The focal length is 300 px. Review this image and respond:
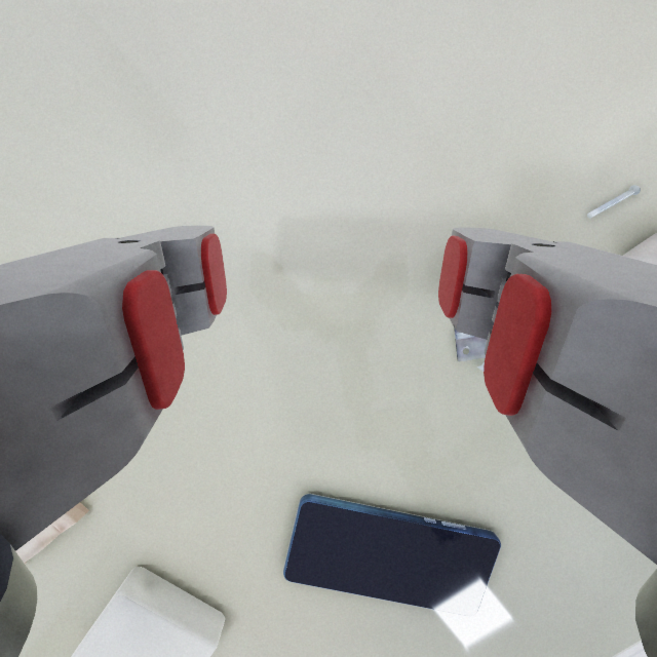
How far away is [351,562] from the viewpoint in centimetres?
23.2

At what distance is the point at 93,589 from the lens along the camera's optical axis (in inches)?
9.70

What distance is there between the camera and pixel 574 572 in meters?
0.246

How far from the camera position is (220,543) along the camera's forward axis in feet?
0.789

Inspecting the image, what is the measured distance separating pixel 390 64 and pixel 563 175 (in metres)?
0.134

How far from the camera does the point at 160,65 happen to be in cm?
18.9

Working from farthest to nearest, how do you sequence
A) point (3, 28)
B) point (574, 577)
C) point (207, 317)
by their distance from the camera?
1. point (574, 577)
2. point (3, 28)
3. point (207, 317)

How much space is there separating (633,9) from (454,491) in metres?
0.340

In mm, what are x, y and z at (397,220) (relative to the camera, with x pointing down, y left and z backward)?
(-73, -47, -204)

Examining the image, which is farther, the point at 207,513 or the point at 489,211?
the point at 207,513

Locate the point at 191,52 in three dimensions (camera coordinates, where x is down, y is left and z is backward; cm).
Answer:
(-17.2, 8.6, -18.8)

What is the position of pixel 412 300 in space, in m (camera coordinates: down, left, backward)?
(-0.020, -0.059, -0.212)

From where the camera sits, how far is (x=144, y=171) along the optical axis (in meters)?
0.198

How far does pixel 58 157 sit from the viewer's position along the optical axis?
197 millimetres

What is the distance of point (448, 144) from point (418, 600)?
0.338m

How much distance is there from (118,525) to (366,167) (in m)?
0.326

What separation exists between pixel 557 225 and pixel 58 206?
33.8cm

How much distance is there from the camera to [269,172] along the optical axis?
199 millimetres

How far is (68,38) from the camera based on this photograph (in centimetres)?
18.7

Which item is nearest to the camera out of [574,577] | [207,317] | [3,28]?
[207,317]

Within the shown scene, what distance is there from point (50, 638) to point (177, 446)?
8.30 inches

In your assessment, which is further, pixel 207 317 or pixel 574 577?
pixel 574 577

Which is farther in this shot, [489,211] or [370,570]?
[370,570]
